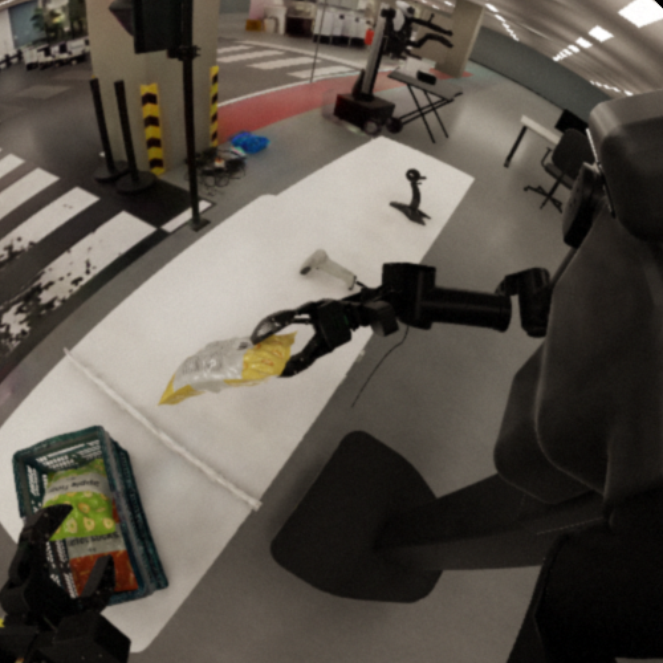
Estimate the camera's range to the black scanner stand seen at (415, 200).
A: 30.0cm
B: 13.9cm
C: 64.5cm
D: 138.6cm
D
Where along the depth axis is the white divider strip seen at (214, 475), counting from the camera?
A: 60.9cm
B: 131.7cm
C: 284.9cm
D: 616.4cm
A
Depth reading at the dark teal crate seen at (154, 581)?
A: 420.6cm
B: 93.1cm
C: 197.9cm
D: 43.8cm
D
Looking at this photo, what's the depth of the surface at (414, 641)?
A: 65.4cm
B: 105.0cm
B
I need the actual distance from the black scanner stand seen at (415, 200) to the yellow silver snack bag seen at (226, 371), not the on-screen one.
A: 118.1cm
B: 191.2cm
A
The light grey barcode scanner seen at (329, 268) is less than 220cm from camera, true?
A: No
B: Yes
B
Which one's nearer, the surface at (550, 356) or the yellow silver snack bag seen at (226, 371)?
A: the yellow silver snack bag seen at (226, 371)
B: the surface at (550, 356)
B
The surface at (643, 283) or the surface at (386, 635): which one is farther away from the camera?
A: the surface at (386, 635)
B: the surface at (643, 283)
A
